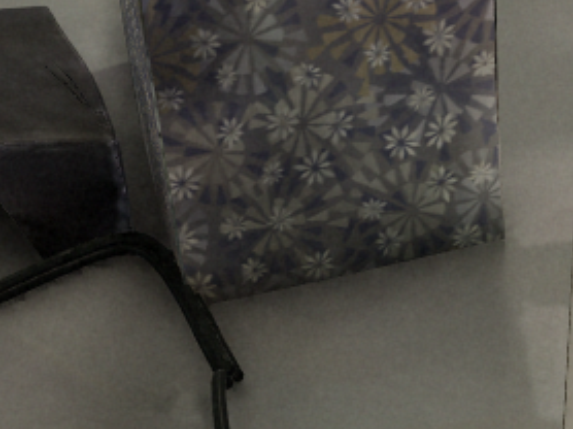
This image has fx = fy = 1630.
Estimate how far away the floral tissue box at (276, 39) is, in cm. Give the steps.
True size ≈ 11.5 cm
Endpoints: (130, 63), (496, 4)
Apparent size = √((496 - 130)² + (63 - 4)²) = 371 px
Distance from the camera = focal length · true size / apparent size = 1630 · 11.5 / 371 = 50.5 cm
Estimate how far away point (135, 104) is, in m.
0.640
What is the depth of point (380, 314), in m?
0.506
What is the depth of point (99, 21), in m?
0.705
